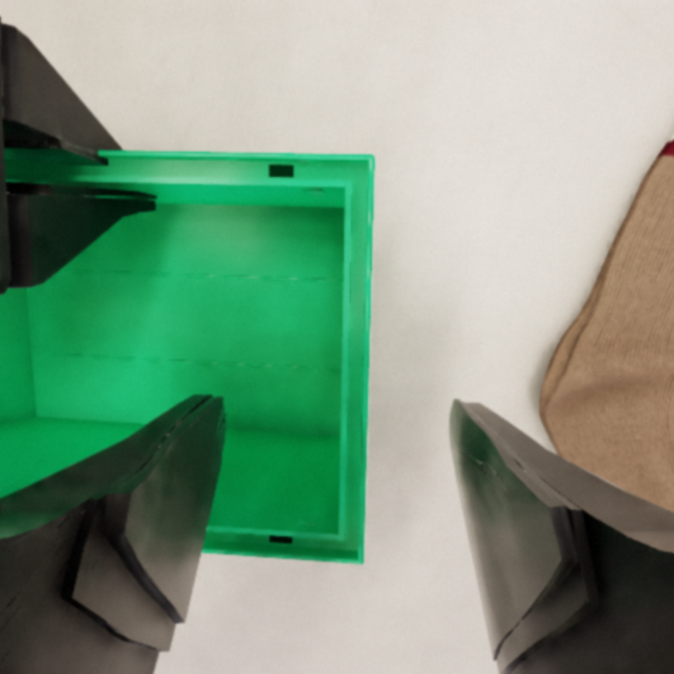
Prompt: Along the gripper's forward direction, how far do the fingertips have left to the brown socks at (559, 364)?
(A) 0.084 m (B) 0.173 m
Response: A

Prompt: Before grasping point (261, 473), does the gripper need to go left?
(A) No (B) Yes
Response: B

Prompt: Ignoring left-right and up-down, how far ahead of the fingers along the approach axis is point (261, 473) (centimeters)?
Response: 1.2 cm

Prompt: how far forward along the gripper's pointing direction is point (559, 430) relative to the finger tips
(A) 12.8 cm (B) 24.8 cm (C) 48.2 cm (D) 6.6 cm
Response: D

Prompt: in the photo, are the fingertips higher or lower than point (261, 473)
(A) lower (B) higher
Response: B

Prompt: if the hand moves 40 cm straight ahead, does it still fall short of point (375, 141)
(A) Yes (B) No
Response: B

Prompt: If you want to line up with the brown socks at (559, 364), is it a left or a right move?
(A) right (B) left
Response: A

